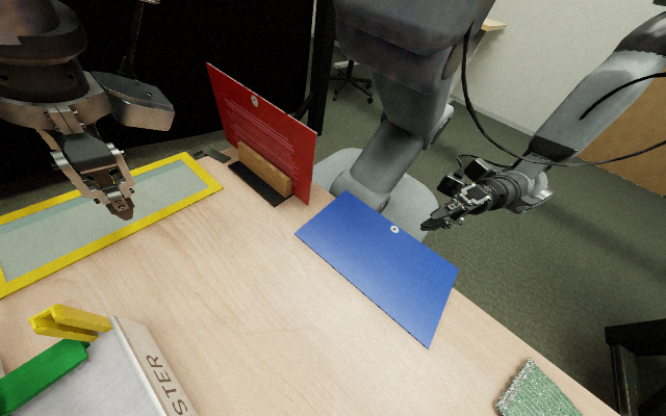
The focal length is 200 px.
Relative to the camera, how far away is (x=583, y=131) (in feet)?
1.18

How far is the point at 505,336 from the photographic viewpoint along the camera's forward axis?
28.1cm

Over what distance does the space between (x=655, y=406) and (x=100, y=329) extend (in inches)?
59.48

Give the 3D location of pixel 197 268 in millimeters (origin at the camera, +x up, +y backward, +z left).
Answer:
(-80, -268, 179)

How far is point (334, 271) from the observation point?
0.974ft

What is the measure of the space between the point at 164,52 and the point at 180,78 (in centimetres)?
10.2

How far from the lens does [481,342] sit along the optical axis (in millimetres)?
270

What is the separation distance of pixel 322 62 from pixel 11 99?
1.24m

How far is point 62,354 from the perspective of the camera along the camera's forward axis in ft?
0.50

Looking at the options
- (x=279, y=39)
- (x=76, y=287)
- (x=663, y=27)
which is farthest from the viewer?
(x=279, y=39)

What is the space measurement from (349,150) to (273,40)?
2.281ft

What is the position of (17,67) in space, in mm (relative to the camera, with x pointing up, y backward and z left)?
(84, -121, 187)

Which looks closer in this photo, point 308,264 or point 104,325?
point 104,325

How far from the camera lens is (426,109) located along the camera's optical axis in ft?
1.54

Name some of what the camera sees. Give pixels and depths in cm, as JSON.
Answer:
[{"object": "wooden holder", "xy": [278, 183], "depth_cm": 34.8}, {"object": "red panel", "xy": [255, 113], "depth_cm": 30.4}, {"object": "blue panel", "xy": [420, 276], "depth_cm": 31.2}]

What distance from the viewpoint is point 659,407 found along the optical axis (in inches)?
27.04

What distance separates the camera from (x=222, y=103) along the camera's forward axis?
352 millimetres

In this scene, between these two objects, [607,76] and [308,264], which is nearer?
[308,264]
